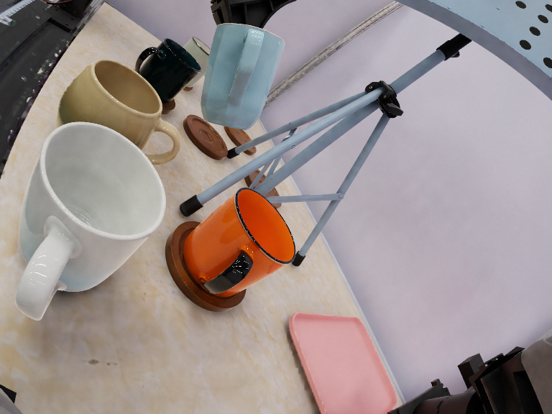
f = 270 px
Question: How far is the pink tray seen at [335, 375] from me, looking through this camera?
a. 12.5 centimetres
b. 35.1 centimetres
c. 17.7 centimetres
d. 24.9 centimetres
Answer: b

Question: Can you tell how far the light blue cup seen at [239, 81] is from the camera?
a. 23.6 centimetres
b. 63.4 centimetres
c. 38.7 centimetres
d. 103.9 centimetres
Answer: a

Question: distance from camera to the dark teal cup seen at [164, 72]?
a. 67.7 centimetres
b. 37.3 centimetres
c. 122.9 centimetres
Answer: b

